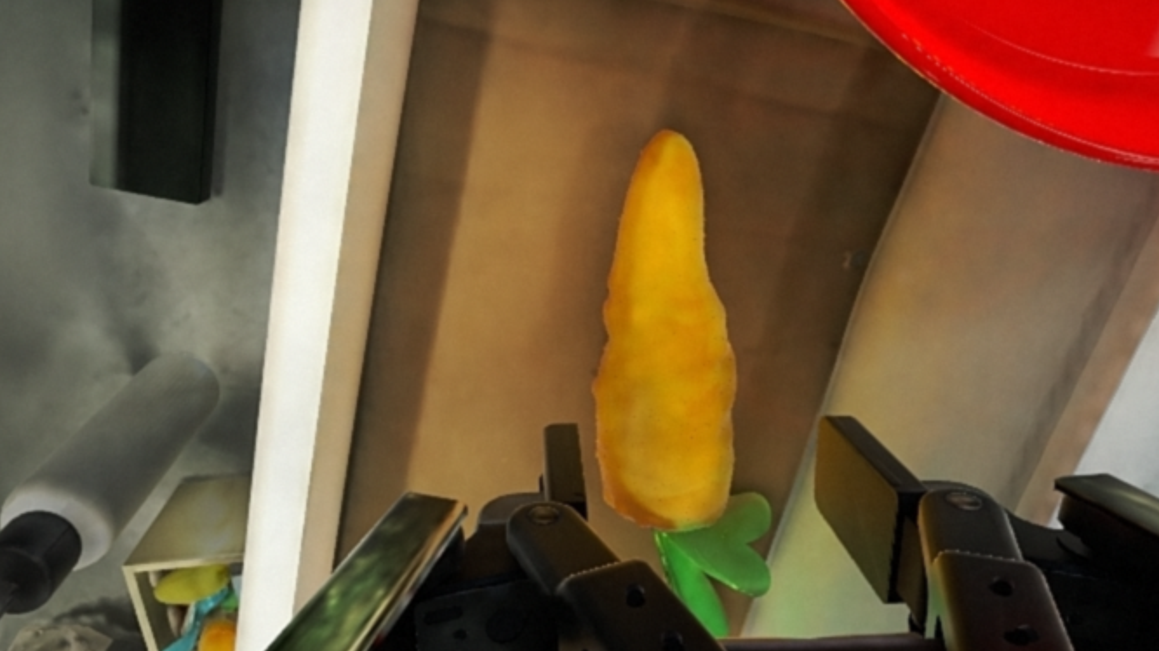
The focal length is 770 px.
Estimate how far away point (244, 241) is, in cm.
68.5
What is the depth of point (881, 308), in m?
0.232
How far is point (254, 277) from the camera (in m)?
0.697
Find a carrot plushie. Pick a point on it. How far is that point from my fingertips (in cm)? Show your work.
Where the fingertips would meet: at (693, 452), depth ~ 17.0 cm
Carrot plushie: at (656, 296), depth ~ 20.1 cm
Ahead = object depth - fingertip depth = 20.1 - 17.0 = 3.1 cm
Right of the fingertips ~ -0.4 cm
Down from the fingertips ~ -3.5 cm
Total distance = sqrt(ahead**2 + right**2 + down**2) = sqrt(3.1**2 + (-0.4)**2 + (-3.5)**2) = 4.7 cm
